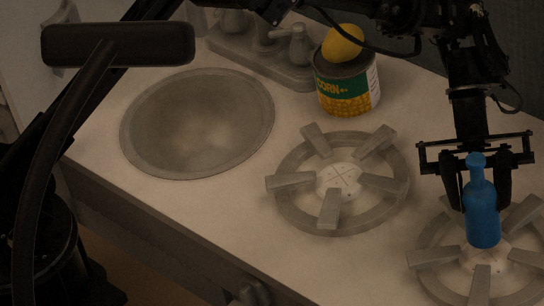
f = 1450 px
**What's the camera depth reading for the oven knob at (x=258, y=295) (meters)?**
1.4

**How far does the camera sit from the spot at (x=273, y=282) (meters)?**
1.3

**How far is the sink bowl at (x=197, y=143) from me, looking through this camera (meters)?**
1.6

**Along the viewing direction, how far away is the tap handle at (x=307, y=44) (meters)?**
1.5

